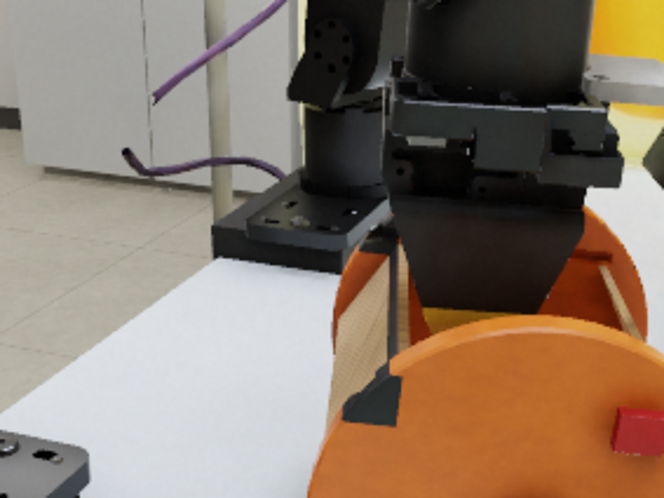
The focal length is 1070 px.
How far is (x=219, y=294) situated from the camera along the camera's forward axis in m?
0.643

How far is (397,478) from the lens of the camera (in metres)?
0.306

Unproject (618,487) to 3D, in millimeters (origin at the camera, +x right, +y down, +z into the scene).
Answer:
(82, 69, 303)

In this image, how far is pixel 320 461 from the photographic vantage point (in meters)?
0.305

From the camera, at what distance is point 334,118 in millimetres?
702

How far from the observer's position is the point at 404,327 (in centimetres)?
34.9

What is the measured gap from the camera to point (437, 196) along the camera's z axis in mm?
326

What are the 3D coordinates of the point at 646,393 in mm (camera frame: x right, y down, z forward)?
(87, 40, 292)

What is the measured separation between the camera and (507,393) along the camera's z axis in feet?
0.965

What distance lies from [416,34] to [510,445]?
4.87 inches

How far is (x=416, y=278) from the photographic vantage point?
32.9 centimetres

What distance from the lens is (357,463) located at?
30.5 cm

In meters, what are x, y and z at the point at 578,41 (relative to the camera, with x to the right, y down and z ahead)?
(0.073, -0.061, 0.311)
